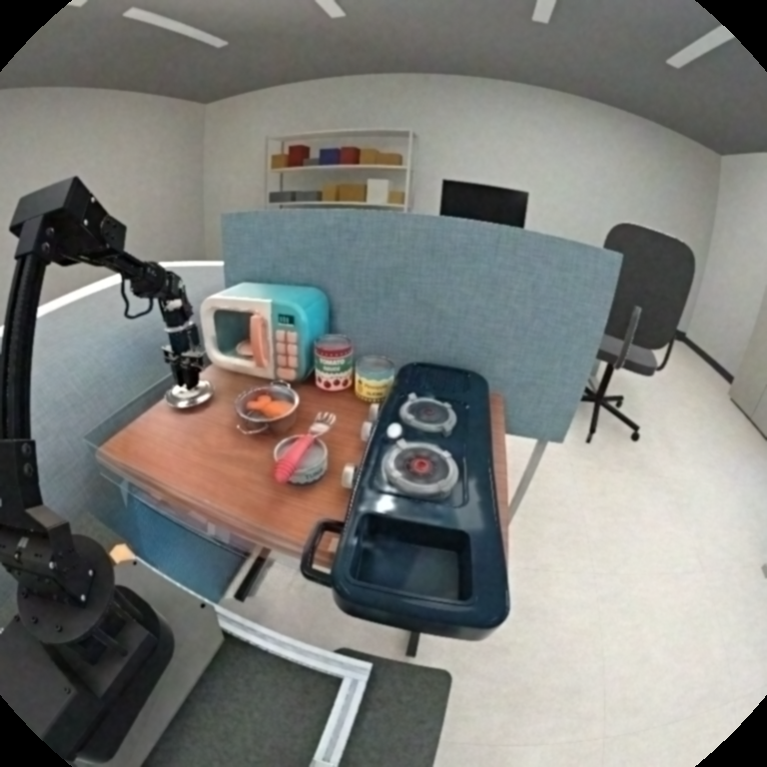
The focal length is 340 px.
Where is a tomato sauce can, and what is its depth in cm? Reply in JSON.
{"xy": [340, 354], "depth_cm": 55.0}
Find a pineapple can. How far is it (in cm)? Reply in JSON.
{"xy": [382, 378], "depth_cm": 54.3}
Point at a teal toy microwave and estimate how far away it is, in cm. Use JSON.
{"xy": [273, 345], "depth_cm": 56.4}
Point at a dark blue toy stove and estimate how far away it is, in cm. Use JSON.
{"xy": [401, 575], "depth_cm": 28.7}
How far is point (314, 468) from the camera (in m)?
0.38
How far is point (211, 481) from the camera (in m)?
0.38
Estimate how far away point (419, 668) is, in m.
0.24
